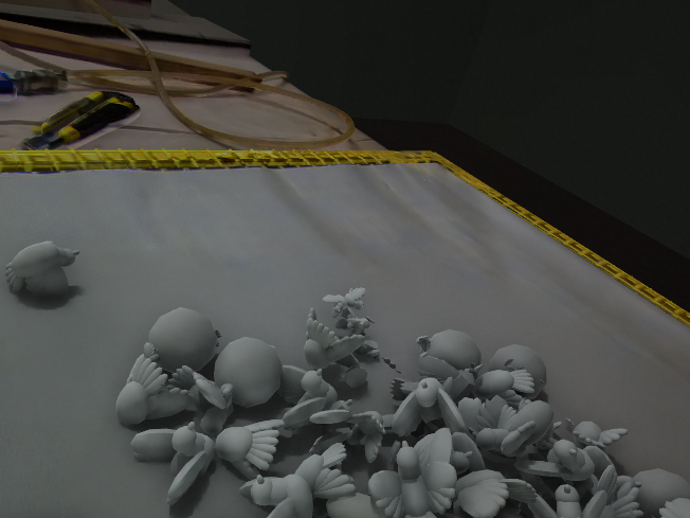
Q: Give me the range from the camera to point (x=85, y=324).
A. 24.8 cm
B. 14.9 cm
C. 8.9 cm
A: A.
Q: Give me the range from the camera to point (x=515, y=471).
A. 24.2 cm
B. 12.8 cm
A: A.
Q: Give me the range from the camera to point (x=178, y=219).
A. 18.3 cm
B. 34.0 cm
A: B.
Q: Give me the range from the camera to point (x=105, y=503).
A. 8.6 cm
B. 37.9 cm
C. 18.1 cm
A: C.
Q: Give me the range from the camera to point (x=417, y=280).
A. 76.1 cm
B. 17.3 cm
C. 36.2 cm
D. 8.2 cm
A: C.
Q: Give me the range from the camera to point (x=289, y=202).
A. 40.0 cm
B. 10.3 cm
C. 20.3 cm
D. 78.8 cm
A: A.
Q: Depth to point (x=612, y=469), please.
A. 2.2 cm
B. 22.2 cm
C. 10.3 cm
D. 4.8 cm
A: B.
